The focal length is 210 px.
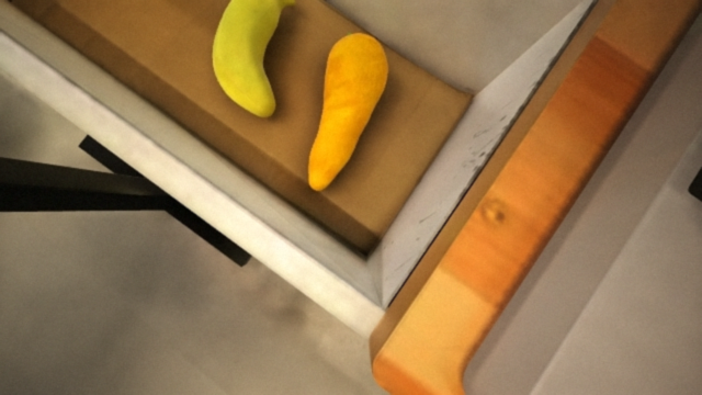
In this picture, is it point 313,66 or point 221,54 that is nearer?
point 221,54

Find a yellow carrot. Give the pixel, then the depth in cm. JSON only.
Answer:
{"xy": [338, 128], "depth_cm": 12.2}

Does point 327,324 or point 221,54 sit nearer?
point 221,54

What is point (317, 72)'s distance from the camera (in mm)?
156

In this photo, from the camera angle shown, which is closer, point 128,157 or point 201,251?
point 128,157

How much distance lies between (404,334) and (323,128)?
11.0 centimetres

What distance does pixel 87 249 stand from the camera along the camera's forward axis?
622mm

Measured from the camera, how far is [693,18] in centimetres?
6.7

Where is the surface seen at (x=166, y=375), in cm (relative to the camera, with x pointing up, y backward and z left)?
(-52.0, -60.4, 53.9)

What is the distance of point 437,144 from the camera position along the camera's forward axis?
0.504 feet

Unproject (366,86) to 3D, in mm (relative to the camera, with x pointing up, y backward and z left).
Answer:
(68, -126, -10)

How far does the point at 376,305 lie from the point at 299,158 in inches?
4.18

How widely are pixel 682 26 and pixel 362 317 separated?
0.466 ft

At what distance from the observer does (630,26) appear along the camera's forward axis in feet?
0.219

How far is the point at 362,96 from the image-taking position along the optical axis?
125 millimetres

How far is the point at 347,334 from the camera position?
24.14 inches

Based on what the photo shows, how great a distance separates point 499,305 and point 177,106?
212 millimetres

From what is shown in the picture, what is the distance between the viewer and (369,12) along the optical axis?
0.517 feet
